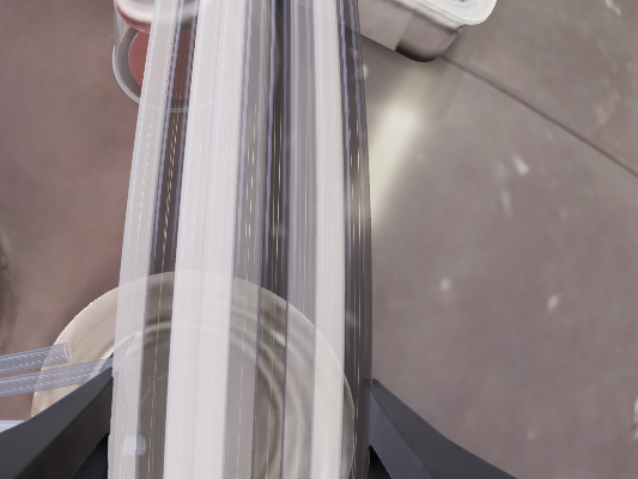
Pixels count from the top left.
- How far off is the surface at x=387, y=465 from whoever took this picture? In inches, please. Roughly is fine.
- approximately 3 inches
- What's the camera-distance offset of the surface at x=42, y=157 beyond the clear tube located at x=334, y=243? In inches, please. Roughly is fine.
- approximately 3 inches
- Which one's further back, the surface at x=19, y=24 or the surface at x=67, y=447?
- the surface at x=19, y=24
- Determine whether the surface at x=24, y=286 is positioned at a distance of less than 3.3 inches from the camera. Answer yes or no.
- no
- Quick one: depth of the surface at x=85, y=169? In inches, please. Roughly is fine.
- approximately 8 inches
